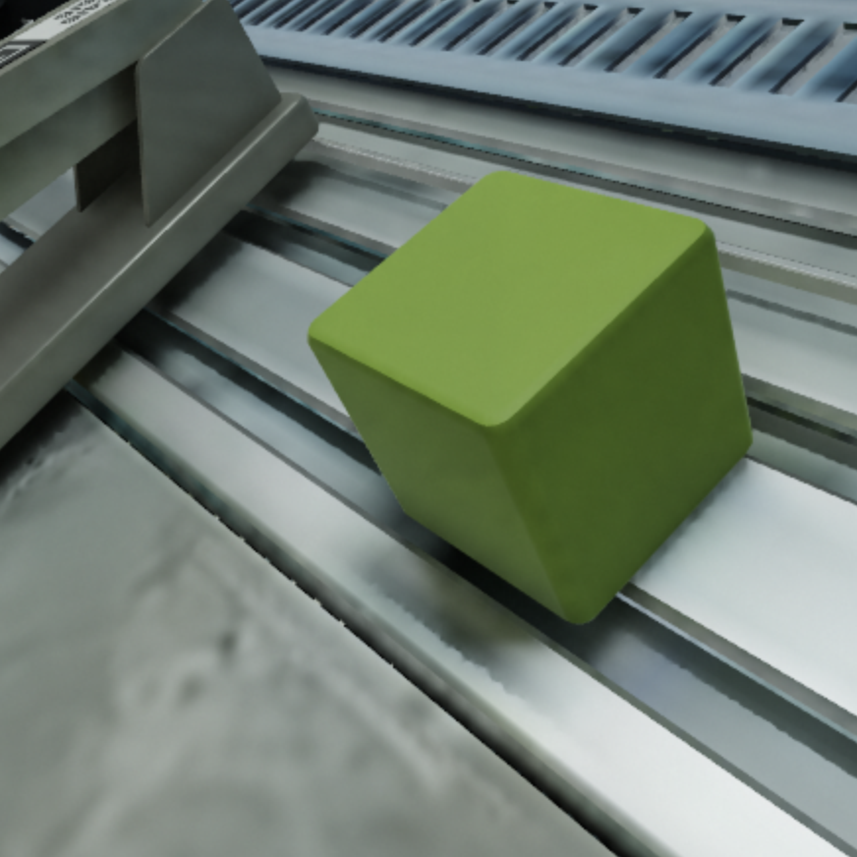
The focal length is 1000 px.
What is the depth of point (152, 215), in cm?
17.0
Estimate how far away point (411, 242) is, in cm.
10.3
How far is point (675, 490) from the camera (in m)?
0.099
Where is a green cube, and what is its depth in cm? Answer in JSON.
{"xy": [565, 421], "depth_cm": 8.4}
